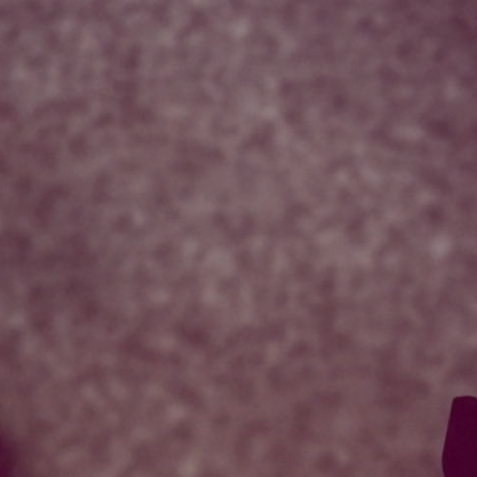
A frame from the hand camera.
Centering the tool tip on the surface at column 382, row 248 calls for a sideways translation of 137 mm to the right.
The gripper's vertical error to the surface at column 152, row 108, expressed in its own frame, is 59 mm down.
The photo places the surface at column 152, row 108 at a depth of 448 mm.
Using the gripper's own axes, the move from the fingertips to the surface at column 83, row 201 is 35 mm to the left, 103 mm down and 313 mm forward.
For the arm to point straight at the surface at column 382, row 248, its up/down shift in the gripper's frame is 126 mm down.
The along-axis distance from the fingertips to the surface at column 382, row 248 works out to 291 mm.
